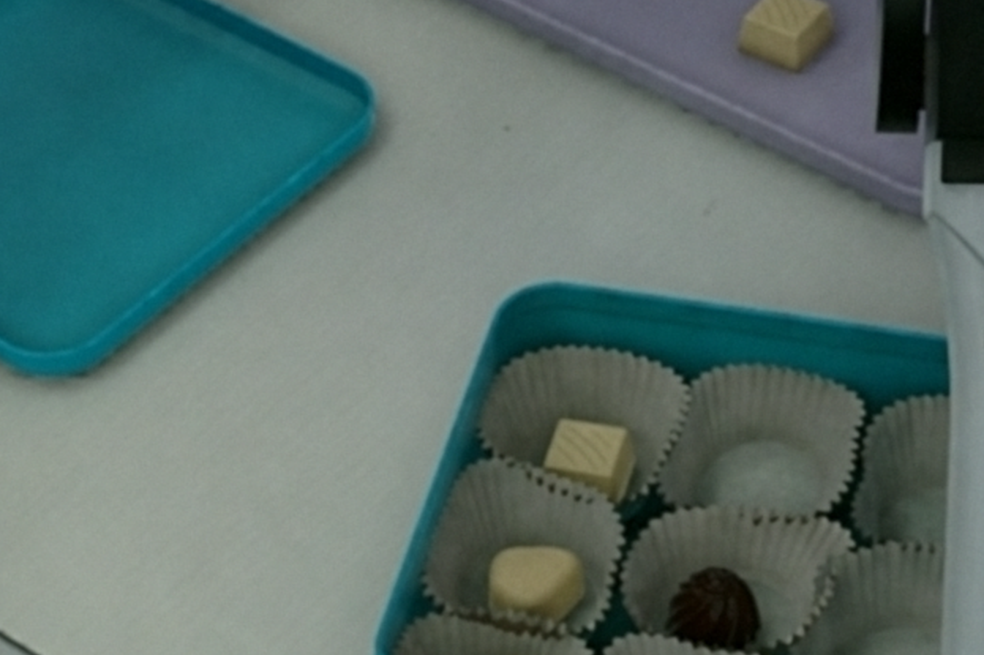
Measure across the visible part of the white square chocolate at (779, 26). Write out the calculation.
Actual size: about 3.2 cm
Endpoints: (748, 14), (827, 45)
Size in the image = sqrt((827 - 748)^2 + (45 - 14)^2) = 85 px
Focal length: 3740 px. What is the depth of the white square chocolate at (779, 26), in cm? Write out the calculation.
Depth = focal length * actual size / size in the image = 3740 * 3.2 / 85 = 140.8 cm
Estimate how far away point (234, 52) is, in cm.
139.4
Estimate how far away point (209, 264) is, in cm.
130.7
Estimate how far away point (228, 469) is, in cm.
124.7
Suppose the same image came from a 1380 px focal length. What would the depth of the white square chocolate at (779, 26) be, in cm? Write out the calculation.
Depth = focal length * actual size / size in the image = 1380 * 3.2 / 85 = 52.0 cm
